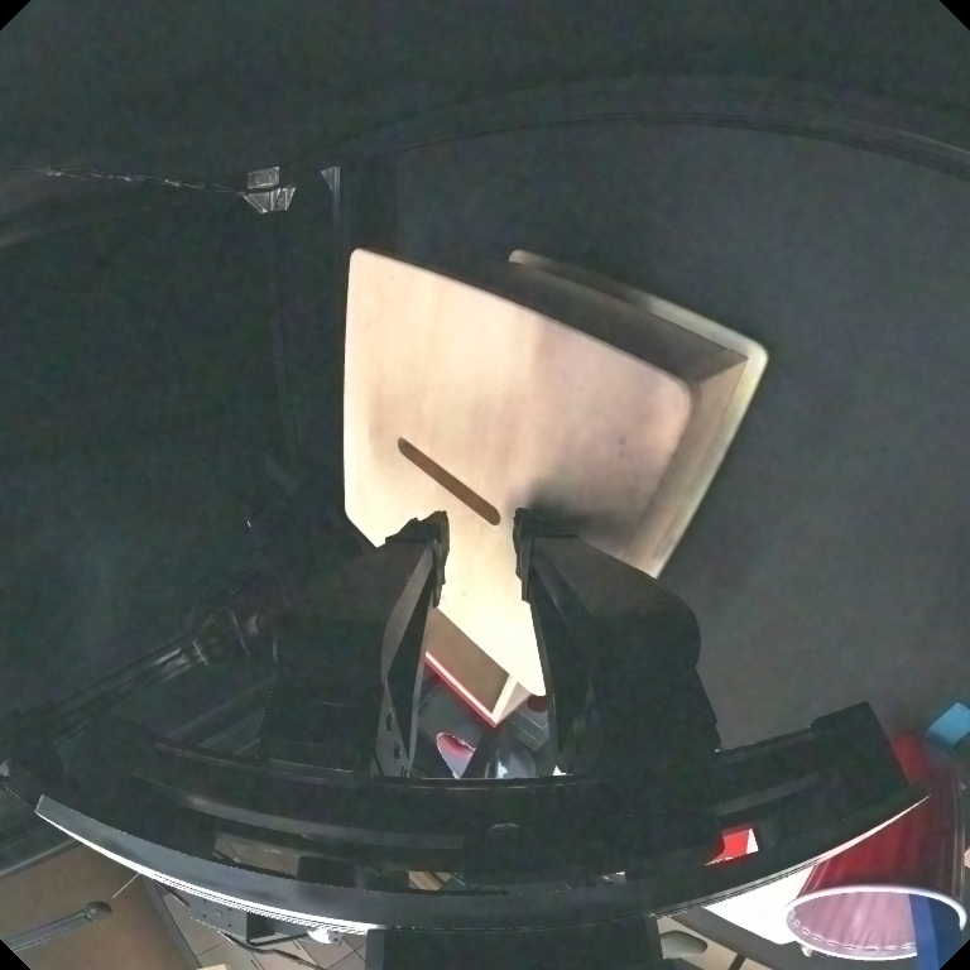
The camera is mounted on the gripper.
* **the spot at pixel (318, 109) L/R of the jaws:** Left.
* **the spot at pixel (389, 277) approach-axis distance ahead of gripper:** 5.7 cm.
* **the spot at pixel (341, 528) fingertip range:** 32.3 cm.
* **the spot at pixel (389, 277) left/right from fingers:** 3.3 cm to the left.
